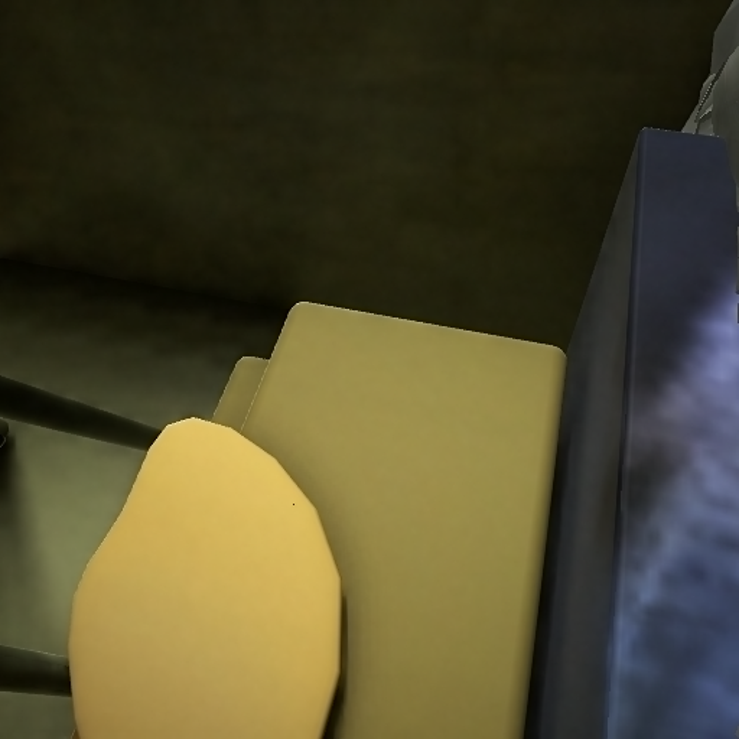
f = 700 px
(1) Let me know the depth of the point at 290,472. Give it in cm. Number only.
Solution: 14
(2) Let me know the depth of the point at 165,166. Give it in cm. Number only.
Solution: 27
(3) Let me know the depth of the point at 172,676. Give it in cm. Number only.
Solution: 11
